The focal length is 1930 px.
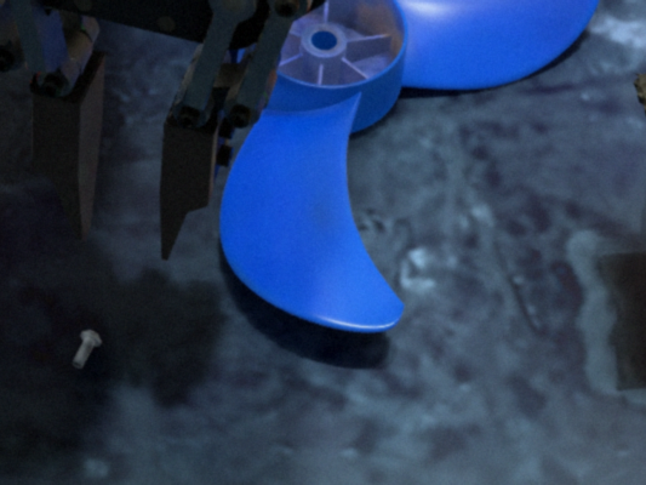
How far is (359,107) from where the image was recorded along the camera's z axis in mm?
572

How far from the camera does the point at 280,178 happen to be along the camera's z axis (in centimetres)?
55.1

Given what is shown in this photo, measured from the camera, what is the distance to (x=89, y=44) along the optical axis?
47.8cm

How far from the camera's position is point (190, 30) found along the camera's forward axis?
44.6 centimetres

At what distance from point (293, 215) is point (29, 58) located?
111 mm

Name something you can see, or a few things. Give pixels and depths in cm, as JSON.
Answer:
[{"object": "small grey screw", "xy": [93, 337], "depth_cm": 51.8}]

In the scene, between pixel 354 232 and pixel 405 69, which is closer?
pixel 354 232

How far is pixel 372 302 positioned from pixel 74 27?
0.11 meters

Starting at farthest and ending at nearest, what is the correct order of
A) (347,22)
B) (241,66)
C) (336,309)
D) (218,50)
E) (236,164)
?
(347,22), (236,164), (336,309), (241,66), (218,50)

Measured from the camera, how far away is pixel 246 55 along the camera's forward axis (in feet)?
1.55

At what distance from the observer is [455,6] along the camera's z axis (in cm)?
59.7

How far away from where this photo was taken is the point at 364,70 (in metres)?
0.59

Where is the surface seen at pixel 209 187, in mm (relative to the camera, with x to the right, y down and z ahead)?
(-29, -14, 486)

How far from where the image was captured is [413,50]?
592 mm

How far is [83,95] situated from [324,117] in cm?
10.6

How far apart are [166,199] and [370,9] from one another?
5.25 inches

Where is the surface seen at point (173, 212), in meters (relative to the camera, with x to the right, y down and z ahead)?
(-0.038, -0.008, 0.498)

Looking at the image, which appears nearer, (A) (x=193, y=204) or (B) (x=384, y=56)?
(A) (x=193, y=204)
